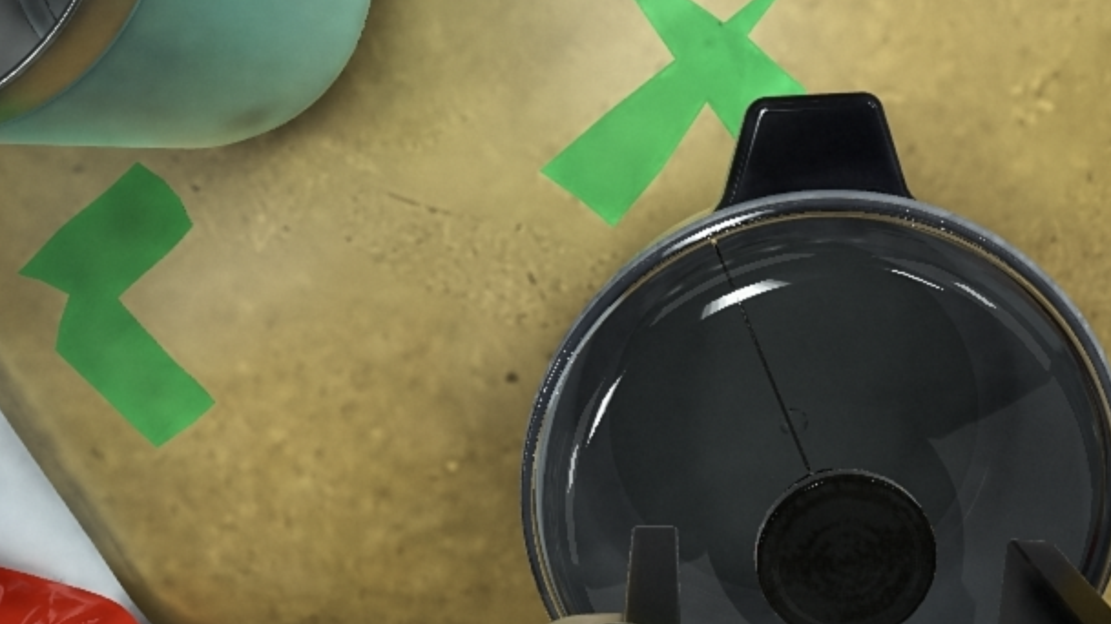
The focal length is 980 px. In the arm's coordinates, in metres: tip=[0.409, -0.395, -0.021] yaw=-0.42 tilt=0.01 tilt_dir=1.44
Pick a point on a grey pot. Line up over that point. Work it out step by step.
Grey pot: at (843, 150)
Spot straight below the gripper: (828, 562)
Error right in the picture ~ 0.003 m
Error up in the picture ~ 0.070 m
Picture right, in the arm's axes = (cos(yaw), sin(yaw)) = (cos(-0.42), sin(-0.42)) = (0.913, -0.408)
Picture up, in the arm's axes = (-sin(yaw), cos(yaw)) = (0.408, 0.913)
Move = error right * picture right + error up * picture up = 0.003 * (0.913, -0.408) + 0.070 * (0.408, 0.913) = (0.031, 0.063) m
Target = tip + move = (0.409, -0.395) + (0.031, 0.063) = (0.440, -0.332) m
Length of the move = sqrt(0.031**2 + 0.063**2) = 0.070 m
Already lined up (within 0.02 m)? 0.070 >= 0.02, so no
